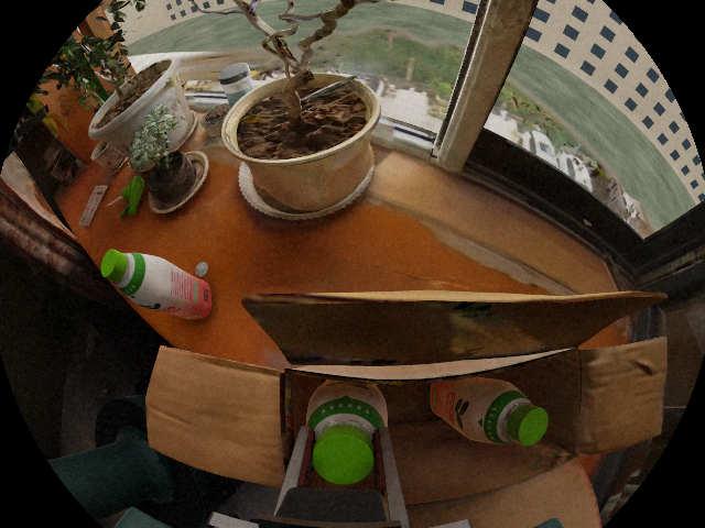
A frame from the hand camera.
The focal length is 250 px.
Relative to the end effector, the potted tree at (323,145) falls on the left.
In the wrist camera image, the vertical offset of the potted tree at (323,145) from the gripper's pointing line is 0.222m up.
